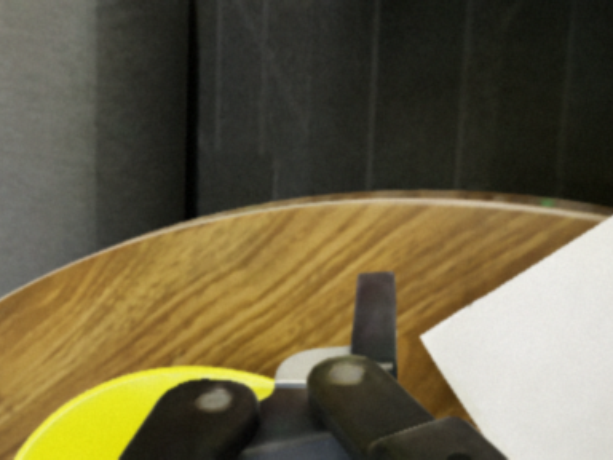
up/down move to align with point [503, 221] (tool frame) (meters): down by 0.03
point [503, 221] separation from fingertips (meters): 0.13
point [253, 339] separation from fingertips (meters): 0.18
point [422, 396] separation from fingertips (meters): 0.16
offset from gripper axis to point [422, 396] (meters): left by 0.02, down by 0.10
